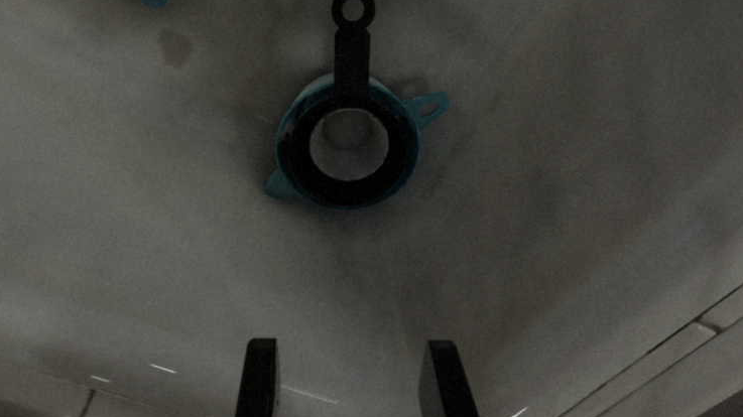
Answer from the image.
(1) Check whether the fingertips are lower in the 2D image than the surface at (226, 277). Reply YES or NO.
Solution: YES
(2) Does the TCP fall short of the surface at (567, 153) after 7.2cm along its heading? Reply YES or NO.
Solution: YES
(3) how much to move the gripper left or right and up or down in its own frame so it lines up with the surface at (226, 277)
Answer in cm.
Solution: 6.0cm left, 7.7cm down
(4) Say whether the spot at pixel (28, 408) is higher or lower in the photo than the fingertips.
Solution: lower
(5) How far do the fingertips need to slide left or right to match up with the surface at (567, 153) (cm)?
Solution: 11.7cm right
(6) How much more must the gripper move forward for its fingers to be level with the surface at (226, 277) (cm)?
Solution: approx. 11.2cm
